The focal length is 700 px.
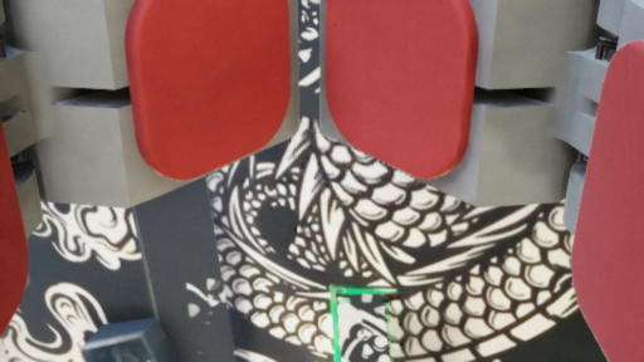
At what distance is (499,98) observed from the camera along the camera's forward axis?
3.97 inches

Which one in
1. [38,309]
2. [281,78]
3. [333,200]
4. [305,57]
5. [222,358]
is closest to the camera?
[281,78]

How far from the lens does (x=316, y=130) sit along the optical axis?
0.825 ft

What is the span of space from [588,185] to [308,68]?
6.84 inches

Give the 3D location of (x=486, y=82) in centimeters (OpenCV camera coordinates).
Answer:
(2.2, -1.3, 9.6)

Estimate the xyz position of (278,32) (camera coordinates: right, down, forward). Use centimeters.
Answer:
(-0.7, -2.4, 11.4)

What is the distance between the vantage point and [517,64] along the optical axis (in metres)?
0.095

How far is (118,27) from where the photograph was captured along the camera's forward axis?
93mm

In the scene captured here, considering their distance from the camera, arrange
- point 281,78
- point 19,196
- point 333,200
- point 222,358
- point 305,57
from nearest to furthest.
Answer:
point 19,196 < point 281,78 < point 305,57 < point 333,200 < point 222,358

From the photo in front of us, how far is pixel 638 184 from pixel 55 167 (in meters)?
0.078

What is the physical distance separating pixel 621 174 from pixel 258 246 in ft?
0.727

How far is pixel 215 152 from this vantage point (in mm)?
110

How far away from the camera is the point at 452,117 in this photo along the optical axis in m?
0.099

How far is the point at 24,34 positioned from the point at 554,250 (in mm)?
198

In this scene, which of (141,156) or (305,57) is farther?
(305,57)

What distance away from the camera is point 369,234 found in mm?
264

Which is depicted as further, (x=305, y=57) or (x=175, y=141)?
(x=305, y=57)

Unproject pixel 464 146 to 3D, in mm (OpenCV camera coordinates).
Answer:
(21, -5, 101)

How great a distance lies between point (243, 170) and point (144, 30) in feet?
0.574

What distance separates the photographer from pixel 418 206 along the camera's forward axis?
0.253m

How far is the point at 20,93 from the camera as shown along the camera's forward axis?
95 millimetres

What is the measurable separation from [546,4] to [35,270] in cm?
28.9

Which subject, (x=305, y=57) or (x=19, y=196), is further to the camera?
(x=305, y=57)
